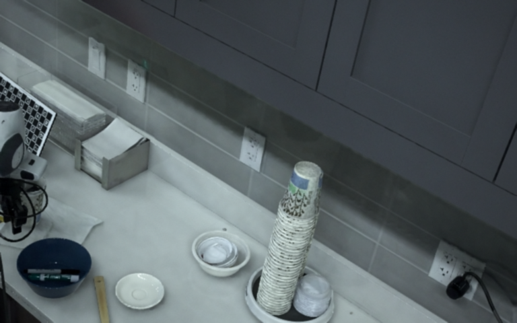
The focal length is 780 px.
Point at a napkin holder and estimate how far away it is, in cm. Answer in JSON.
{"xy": [134, 161], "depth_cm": 228.6}
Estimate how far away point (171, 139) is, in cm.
226.8
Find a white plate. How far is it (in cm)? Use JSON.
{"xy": [141, 297], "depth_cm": 192.4}
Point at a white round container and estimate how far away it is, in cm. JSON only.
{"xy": [209, 254], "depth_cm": 205.2}
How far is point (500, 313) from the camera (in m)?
1.766
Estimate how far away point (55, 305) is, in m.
1.868
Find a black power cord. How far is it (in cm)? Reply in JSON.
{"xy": [460, 290], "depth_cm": 175.0}
